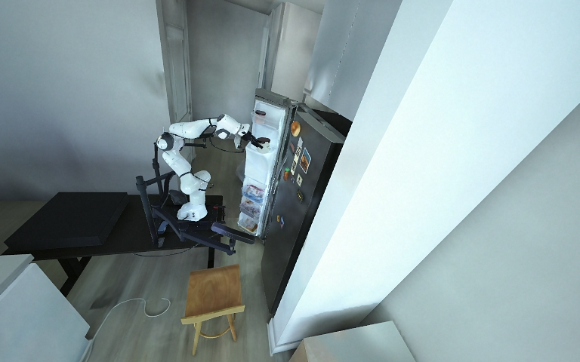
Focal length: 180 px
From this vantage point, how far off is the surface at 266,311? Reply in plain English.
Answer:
The distance from the camera to the surface at 266,311 is 5.9 feet.
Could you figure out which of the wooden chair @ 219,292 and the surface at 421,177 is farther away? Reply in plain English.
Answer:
Checking the wooden chair @ 219,292 against the surface at 421,177, the farther from the camera turns out to be the wooden chair @ 219,292.
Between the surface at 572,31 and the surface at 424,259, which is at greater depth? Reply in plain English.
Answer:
Seen from the camera, of the surface at 572,31 and the surface at 424,259 the further one is the surface at 424,259.
